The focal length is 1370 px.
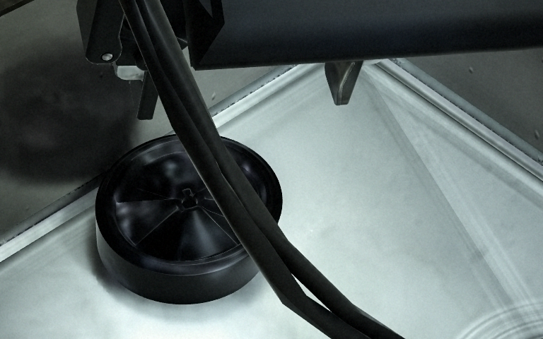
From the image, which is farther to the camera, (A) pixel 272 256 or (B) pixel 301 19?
(B) pixel 301 19

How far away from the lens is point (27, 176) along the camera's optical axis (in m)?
0.649

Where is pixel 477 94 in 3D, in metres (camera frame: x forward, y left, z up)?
(0.749, -0.113, 0.041)

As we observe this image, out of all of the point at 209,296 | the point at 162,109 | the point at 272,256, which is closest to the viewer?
the point at 272,256

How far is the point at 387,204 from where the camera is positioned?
717 mm

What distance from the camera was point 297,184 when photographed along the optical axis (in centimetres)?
71.8

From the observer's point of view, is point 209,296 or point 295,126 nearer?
point 209,296

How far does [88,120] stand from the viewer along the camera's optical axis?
0.659m

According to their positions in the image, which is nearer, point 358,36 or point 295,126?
point 358,36

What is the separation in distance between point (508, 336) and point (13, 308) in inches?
9.38

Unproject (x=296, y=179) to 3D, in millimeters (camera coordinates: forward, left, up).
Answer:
(721, -13, -5)

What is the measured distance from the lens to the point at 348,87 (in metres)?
0.600

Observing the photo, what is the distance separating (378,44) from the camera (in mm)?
427

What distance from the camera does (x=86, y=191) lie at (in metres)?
0.690

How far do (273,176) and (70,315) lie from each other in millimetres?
121

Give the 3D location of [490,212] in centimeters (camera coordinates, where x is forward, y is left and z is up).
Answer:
(72.0, -11.5, -2.3)

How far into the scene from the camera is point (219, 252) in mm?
651

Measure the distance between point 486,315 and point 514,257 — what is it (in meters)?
0.042

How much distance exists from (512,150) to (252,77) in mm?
147

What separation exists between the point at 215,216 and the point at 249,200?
0.356 metres

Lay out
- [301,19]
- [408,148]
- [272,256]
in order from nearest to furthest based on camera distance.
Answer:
[272,256]
[301,19]
[408,148]

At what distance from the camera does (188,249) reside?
65.1 cm

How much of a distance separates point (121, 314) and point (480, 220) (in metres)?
0.197
